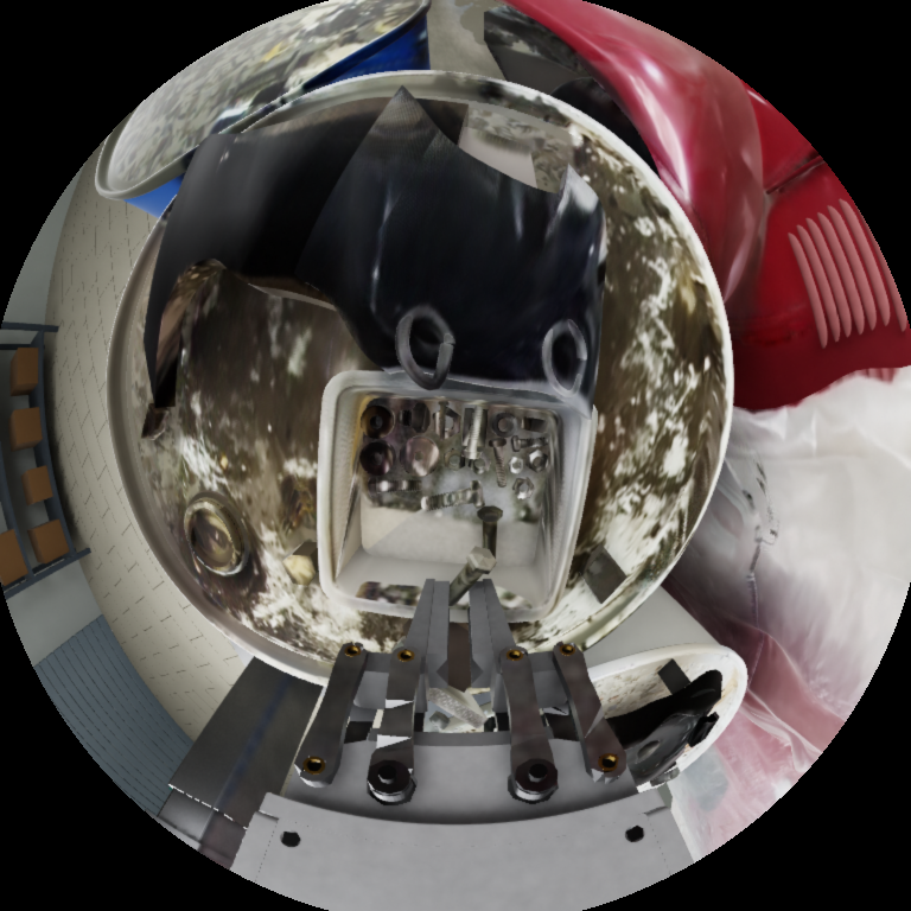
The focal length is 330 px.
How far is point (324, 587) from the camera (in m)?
0.18
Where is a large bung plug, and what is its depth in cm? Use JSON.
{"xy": [209, 528], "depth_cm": 22.3}
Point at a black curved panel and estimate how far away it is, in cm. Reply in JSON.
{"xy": [416, 188], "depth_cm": 11.8}
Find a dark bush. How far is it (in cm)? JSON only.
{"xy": [388, 454], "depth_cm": 19.5}
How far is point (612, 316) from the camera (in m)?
0.20
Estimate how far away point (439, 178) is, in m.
0.12
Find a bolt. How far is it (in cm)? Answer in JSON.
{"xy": [476, 567], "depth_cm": 13.6}
